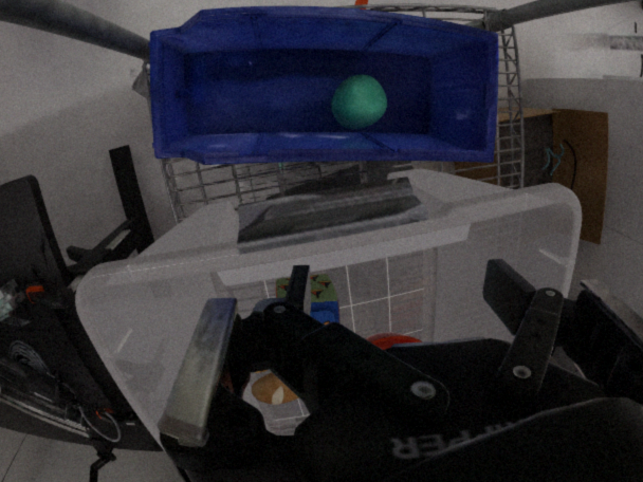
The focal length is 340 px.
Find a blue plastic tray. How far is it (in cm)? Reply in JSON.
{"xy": [438, 112], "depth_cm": 40.4}
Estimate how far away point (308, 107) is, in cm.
40.6
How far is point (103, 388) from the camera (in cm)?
45.9
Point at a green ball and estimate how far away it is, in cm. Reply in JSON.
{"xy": [357, 108], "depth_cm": 35.7}
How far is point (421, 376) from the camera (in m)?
0.069
